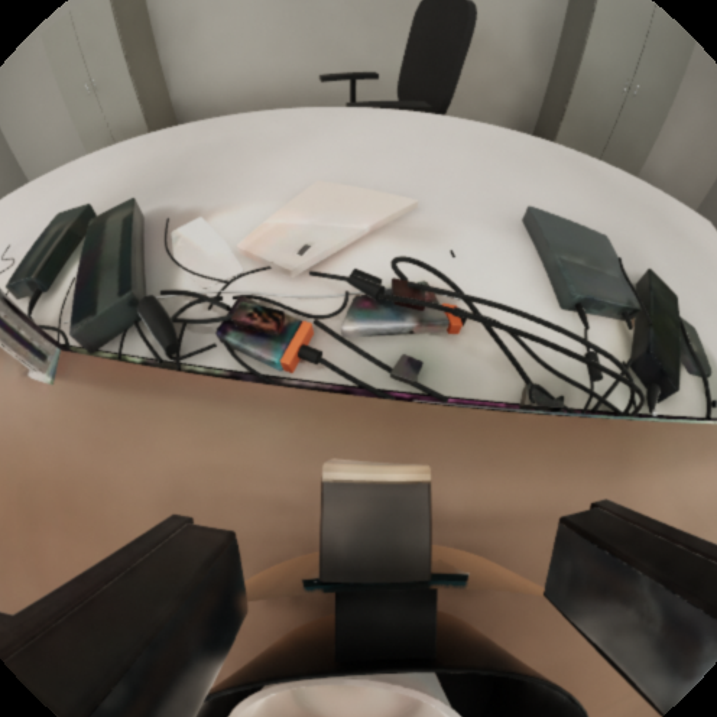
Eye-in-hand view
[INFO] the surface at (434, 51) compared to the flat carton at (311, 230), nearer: the flat carton at (311, 230)
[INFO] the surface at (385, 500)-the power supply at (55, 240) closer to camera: the surface at (385, 500)
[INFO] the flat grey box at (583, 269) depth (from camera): 318 millimeters
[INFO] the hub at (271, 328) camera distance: 272 millimeters
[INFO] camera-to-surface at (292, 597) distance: 183 millimeters
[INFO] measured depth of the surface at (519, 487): 220 millimeters
